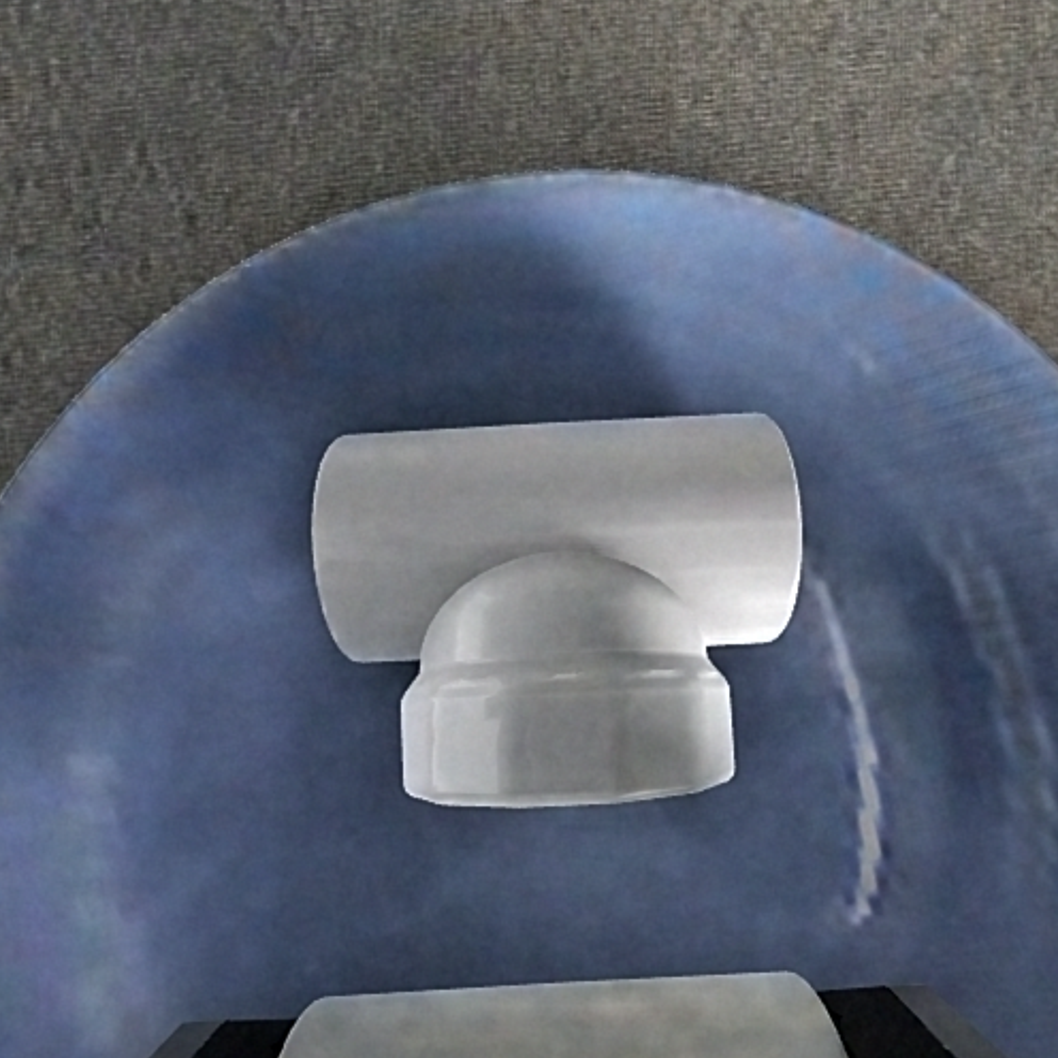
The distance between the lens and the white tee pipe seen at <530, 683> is 7.3 centimeters.
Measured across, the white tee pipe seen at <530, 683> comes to 6.3 centimeters.
